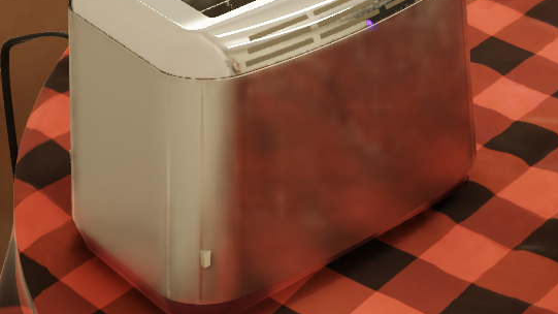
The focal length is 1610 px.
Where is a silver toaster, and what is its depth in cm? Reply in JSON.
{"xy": [203, 125], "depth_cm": 85.2}
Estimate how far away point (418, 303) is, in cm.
94.4
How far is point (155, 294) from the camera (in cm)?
92.6
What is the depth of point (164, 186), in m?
0.877
